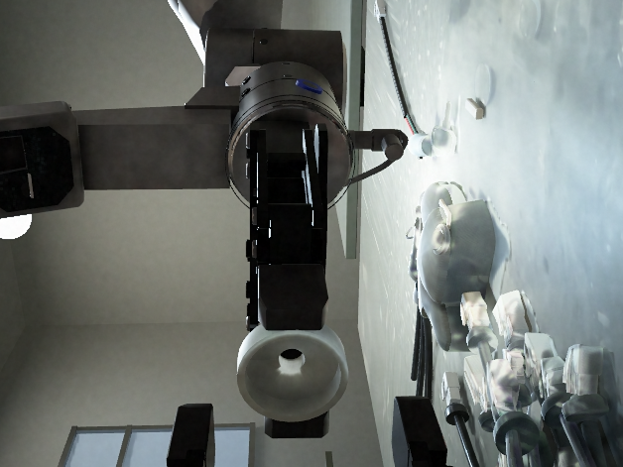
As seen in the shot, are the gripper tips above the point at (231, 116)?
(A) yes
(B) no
(B)
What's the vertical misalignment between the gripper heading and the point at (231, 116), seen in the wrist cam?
Up 0.015 metres.
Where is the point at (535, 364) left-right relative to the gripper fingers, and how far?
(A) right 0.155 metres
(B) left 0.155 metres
(A)
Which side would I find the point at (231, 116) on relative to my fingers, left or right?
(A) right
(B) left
(B)
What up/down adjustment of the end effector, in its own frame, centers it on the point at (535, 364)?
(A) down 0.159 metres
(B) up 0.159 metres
(A)
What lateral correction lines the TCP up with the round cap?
Left 0.003 metres.
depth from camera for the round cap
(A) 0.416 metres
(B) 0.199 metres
(B)
